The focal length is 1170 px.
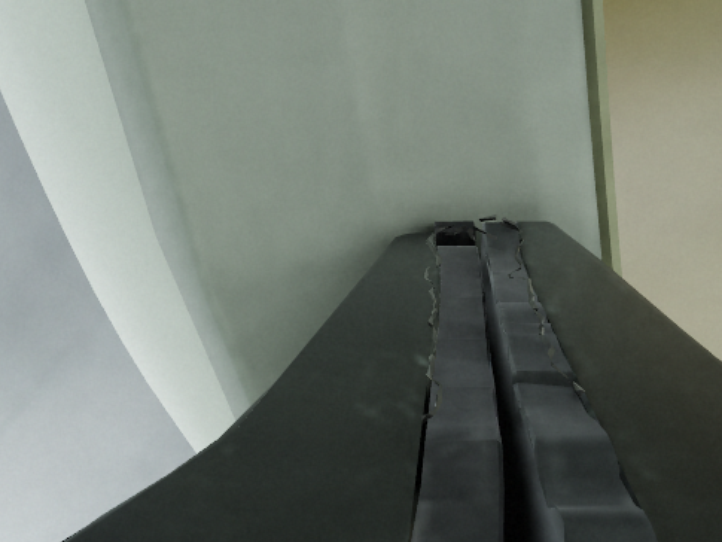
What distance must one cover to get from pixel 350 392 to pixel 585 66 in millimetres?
38

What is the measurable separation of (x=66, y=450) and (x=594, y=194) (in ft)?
1.702

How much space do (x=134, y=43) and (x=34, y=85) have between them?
1.21 inches

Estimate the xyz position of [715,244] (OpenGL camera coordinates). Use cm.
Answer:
(7.5, 0.6, -24.5)

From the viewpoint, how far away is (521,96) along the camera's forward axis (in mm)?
76

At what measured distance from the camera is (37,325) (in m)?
0.531

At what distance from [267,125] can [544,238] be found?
18 mm

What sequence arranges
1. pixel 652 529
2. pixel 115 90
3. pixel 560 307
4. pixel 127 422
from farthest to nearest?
pixel 127 422, pixel 115 90, pixel 560 307, pixel 652 529

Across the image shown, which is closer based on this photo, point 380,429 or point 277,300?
point 380,429

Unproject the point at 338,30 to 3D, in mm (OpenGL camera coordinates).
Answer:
(-1, 14, -69)

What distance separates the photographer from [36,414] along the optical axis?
0.552m

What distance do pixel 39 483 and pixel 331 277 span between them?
52.3 centimetres

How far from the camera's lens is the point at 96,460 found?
0.580 meters

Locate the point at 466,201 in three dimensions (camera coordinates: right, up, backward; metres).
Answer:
(0.007, 0.005, -0.078)

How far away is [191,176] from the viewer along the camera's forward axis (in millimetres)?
75

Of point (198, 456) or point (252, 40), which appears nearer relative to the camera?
point (198, 456)

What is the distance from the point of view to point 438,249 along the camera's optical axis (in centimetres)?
7.3

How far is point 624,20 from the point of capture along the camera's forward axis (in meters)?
0.326

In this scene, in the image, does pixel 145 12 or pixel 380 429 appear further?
pixel 145 12

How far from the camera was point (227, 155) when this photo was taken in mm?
74

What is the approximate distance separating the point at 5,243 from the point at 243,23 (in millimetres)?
460

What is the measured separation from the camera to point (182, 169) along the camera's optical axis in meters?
0.074

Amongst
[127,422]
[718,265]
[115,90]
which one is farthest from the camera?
[127,422]
